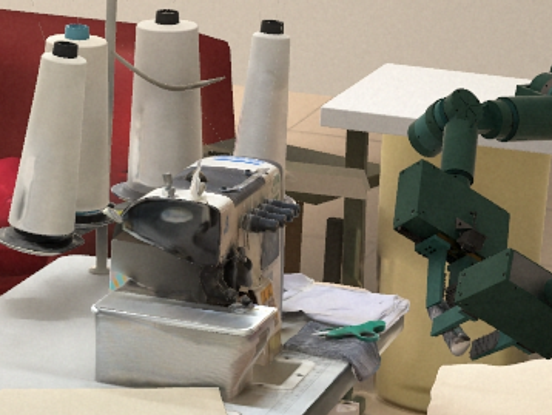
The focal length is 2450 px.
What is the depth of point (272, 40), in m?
3.474
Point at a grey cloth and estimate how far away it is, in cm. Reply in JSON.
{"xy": [361, 360], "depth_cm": 326.8}
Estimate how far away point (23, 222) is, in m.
3.326
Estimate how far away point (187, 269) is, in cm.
313.1
